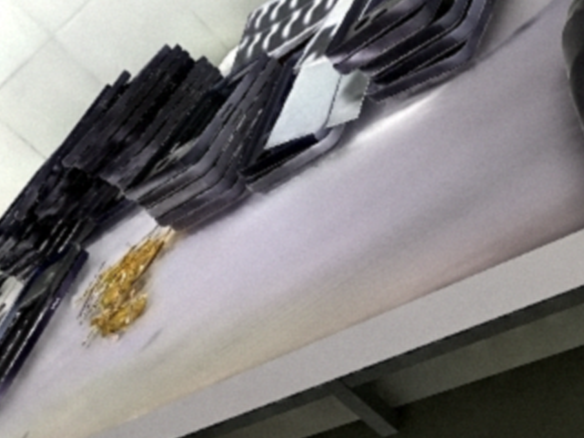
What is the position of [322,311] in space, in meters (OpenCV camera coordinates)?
(0.015, 0.043, 0.313)

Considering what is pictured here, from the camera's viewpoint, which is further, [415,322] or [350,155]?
[350,155]

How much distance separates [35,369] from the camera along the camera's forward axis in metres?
0.56

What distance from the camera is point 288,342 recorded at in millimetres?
316

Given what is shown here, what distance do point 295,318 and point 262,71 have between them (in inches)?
12.01

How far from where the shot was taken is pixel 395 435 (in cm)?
129.9

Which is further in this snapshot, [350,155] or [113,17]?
[113,17]

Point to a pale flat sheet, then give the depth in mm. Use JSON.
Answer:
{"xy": [302, 99], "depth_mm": 499}

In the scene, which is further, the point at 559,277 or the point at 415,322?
the point at 415,322

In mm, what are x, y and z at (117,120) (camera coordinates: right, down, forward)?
(-160, -92, 619)

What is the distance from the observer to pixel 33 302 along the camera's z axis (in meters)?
0.67

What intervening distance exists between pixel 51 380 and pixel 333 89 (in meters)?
0.30

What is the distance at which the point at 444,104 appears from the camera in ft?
1.21

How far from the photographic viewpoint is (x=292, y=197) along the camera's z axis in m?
0.43

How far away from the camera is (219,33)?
0.88m

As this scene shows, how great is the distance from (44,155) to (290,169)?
0.76 meters

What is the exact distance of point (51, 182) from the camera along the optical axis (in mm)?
695

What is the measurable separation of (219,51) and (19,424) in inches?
22.04
